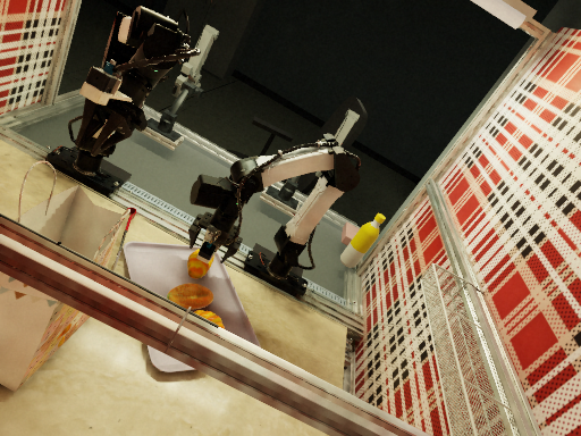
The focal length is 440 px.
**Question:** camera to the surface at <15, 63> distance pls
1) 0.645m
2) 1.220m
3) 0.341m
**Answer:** 2)

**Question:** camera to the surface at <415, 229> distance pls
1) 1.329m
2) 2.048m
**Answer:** 1)

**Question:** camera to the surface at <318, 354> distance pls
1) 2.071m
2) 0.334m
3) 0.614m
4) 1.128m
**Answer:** 4)

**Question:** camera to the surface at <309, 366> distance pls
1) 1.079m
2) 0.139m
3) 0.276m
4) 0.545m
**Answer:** 1)

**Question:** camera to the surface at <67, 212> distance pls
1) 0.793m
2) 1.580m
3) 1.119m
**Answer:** 1)

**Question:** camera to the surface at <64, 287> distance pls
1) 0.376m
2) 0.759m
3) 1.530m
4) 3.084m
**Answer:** 1)

